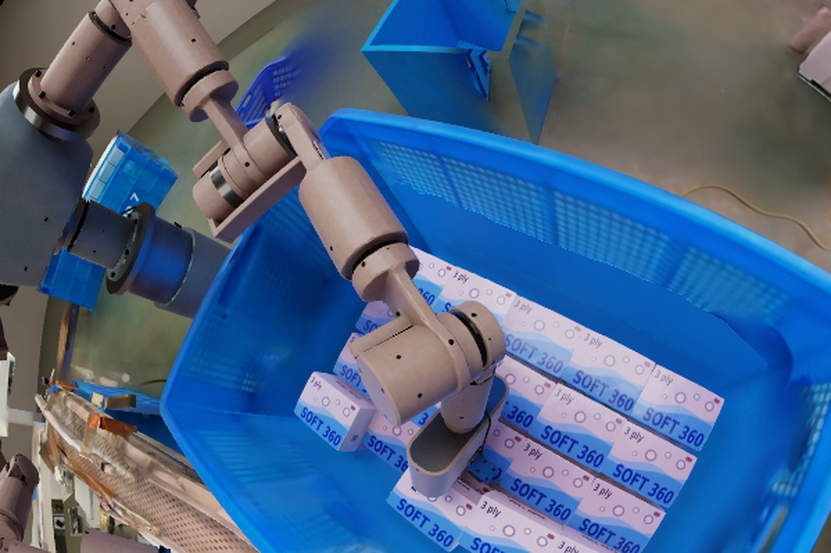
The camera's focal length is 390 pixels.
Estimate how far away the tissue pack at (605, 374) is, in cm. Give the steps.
True size: about 9.0 cm
Edges: (593, 398), (621, 345)
Size in the image = sqrt((621 - 593)^2 + (398 - 345)^2) = 60 px
Distance from the camera = focal length * true size / size in the image = 390 * 9.0 / 60 = 58.5 cm
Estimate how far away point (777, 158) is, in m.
1.066
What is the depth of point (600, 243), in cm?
46.4
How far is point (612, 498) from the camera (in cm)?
51.3
